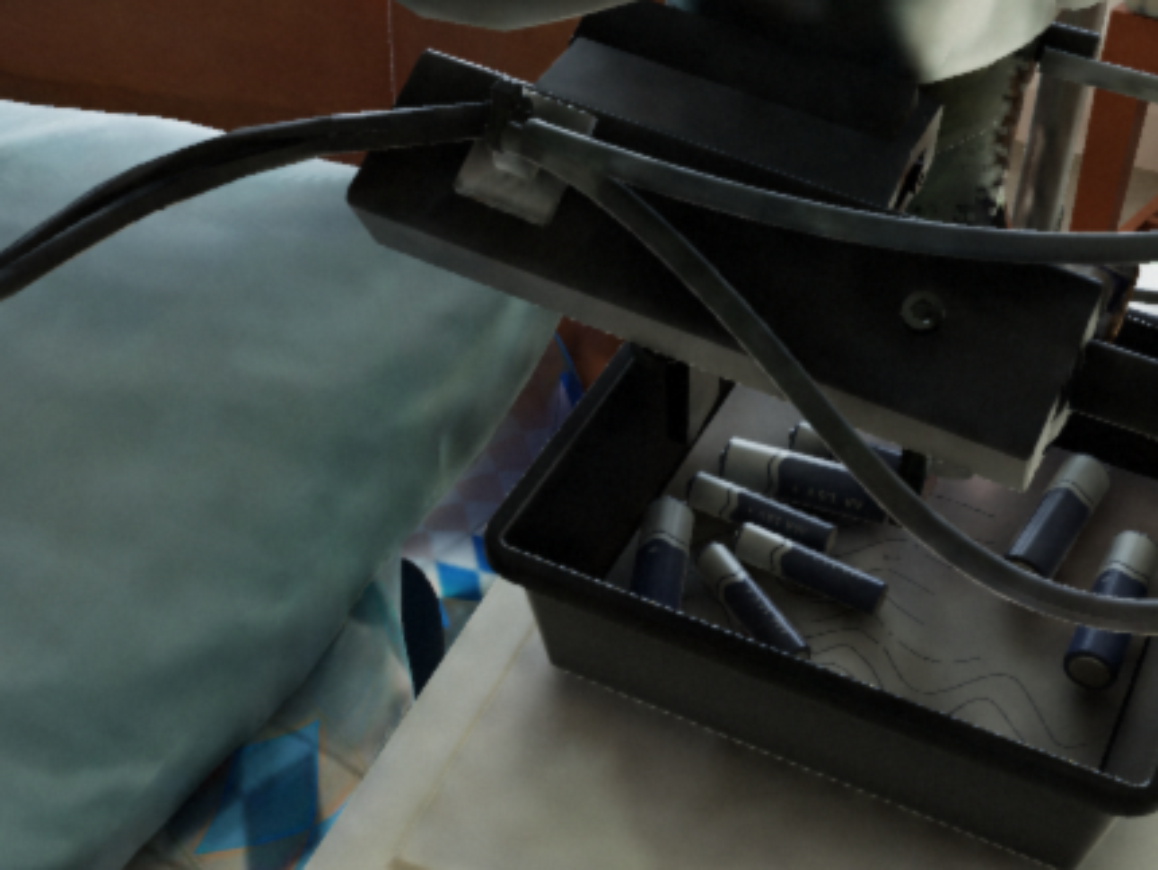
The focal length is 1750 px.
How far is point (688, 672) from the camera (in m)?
0.432
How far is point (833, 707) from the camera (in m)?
0.399
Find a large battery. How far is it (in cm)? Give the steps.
Pixel: (1083, 483)
Edge pixels: (1037, 501), (1082, 529)
Span in the image = sqrt((1082 - 1037)^2 + (529 - 501)^2) = 53 px
Actual span ≈ 1.4 cm
Distance = focal length * actual span / span in the image = 1750 * 1.4 / 53 = 46.2 cm
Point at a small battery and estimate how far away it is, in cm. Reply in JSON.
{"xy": [744, 593], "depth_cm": 46.4}
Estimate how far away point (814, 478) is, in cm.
49.2
